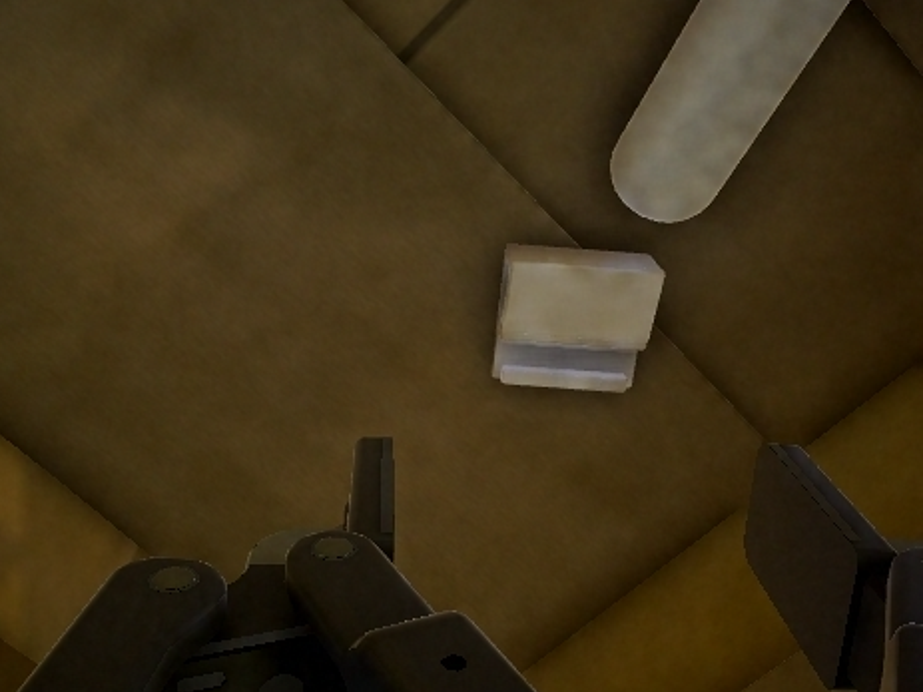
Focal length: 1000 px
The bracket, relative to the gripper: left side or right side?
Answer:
Easy: right.
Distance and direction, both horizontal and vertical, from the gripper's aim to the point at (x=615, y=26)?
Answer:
1.2 in right and 2.8 in up in the gripper frame.
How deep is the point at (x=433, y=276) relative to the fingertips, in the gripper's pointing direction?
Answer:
The point at (x=433, y=276): 5.3 in.
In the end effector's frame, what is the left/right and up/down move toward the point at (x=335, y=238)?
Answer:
To center the point at (x=335, y=238) on the tool axis, the gripper moves 1.9 in left and 0.5 in up.
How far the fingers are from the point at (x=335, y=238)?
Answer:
approx 5.6 in
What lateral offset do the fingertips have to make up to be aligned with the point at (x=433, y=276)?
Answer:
I'd say 0.8 in left.
